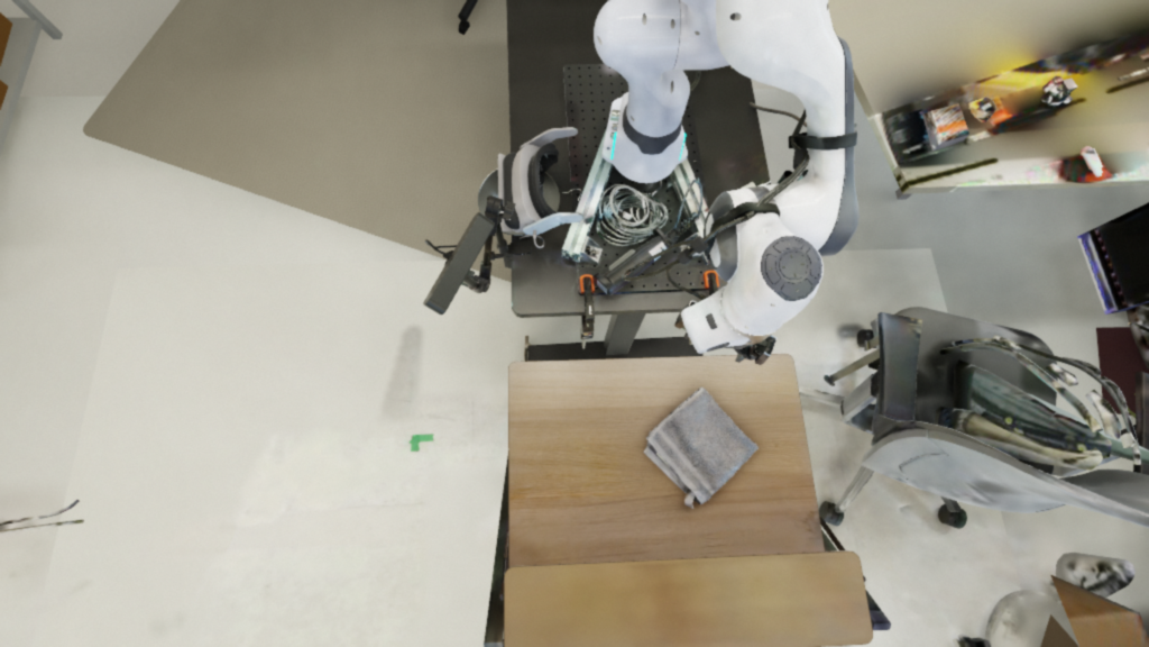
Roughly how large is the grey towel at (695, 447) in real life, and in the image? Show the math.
Real size ≈ 17.2 cm
Endpoints: (667, 416), (726, 481)
Size in the image = √((726 - 667)² + (481 - 416)²) = 88 px
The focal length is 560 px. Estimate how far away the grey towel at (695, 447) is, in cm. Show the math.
Depth = focal length × real size / size in the image = 560 × 17.2 / 88 = 109.5 cm
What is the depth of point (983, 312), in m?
2.057
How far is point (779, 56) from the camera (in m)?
0.563
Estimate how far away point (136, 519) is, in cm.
173.5
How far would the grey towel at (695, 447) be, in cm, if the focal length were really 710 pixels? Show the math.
Depth = focal length × real size / size in the image = 710 × 17.2 / 88 = 138.8 cm
